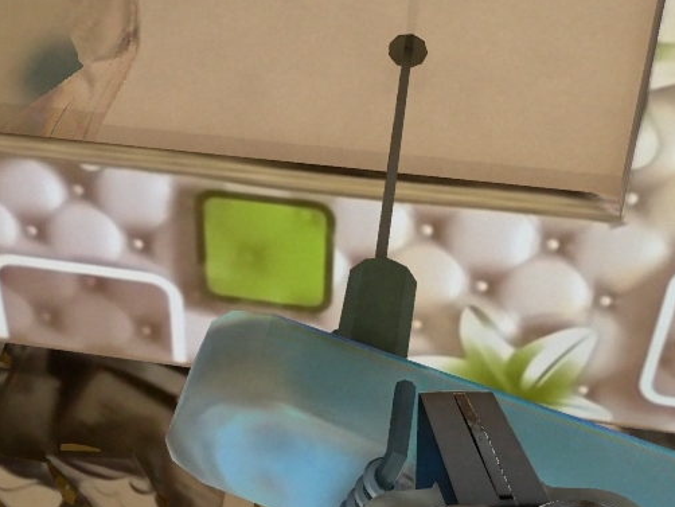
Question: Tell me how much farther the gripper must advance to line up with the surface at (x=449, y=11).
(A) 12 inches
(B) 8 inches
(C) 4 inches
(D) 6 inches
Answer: (A) 12 inches

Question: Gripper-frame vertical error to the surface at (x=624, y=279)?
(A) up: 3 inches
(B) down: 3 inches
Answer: (B) down: 3 inches

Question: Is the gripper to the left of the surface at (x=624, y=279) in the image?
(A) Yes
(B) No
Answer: (A) Yes

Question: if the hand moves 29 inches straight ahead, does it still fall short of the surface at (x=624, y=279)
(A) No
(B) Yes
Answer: (A) No

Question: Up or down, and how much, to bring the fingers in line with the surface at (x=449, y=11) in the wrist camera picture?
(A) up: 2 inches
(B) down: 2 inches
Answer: (A) up: 2 inches

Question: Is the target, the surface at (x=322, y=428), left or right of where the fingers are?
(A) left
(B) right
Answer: (A) left

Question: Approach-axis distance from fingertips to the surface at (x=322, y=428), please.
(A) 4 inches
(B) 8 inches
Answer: (A) 4 inches

